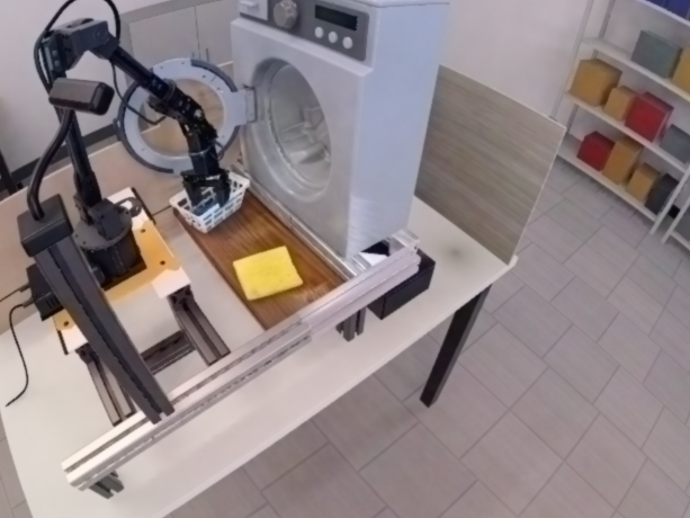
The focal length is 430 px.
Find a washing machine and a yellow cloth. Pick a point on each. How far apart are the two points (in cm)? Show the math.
Washing machine: at (378, 99), depth ≈ 53.9 cm
Yellow cloth: at (276, 265), depth ≈ 77.7 cm
Gap in the image plane ≈ 27.7 cm
Depth gap = 77.7 − 53.9 = 23.8 cm
Straight-line distance = √(gap in the image plane² + depth gap²) = √(27.7² + 23.8²) = 36.5 cm
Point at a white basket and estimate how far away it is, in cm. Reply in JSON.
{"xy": [234, 207], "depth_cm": 86.0}
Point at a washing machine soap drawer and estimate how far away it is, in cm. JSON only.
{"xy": [254, 3], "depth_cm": 57.0}
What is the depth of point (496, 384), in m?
1.658
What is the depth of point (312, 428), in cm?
148.2
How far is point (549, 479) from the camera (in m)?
1.414
